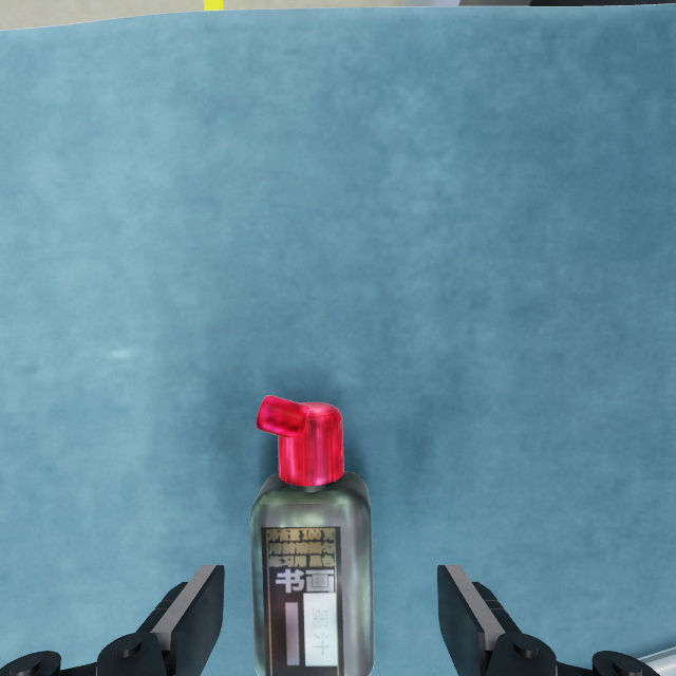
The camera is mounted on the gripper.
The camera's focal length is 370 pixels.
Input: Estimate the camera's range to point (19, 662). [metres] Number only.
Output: 0.077
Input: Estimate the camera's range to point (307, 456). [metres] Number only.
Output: 0.142
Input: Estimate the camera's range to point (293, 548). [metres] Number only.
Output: 0.139
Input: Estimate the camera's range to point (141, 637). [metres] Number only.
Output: 0.085
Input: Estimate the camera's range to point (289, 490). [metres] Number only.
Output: 0.147
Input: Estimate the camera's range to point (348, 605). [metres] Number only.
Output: 0.140
